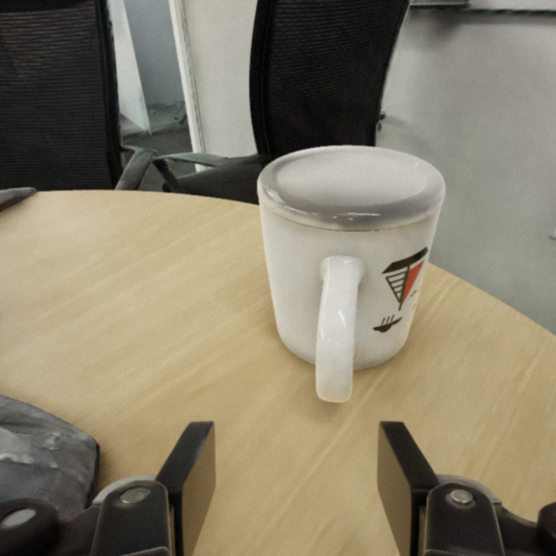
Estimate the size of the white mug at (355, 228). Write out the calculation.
Actual size ≈ 13.2 cm
Endpoints: (345, 145), (373, 366)
Size in the image = √((373 − 345)² + (366 − 145)²) = 223 px
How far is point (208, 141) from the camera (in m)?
1.771
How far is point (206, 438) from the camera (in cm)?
11.3
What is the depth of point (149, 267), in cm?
34.8
